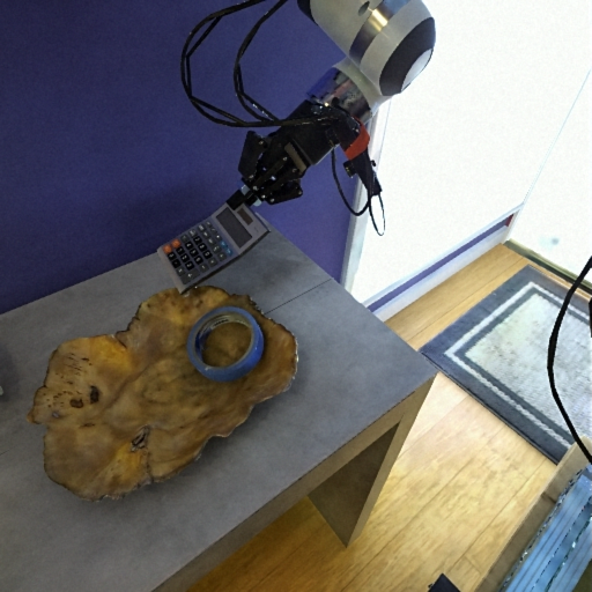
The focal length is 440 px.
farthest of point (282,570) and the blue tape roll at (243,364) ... point (282,570)
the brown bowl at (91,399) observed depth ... 50.7 centimeters
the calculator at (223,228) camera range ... 61.1 centimeters
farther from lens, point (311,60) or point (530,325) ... point (530,325)
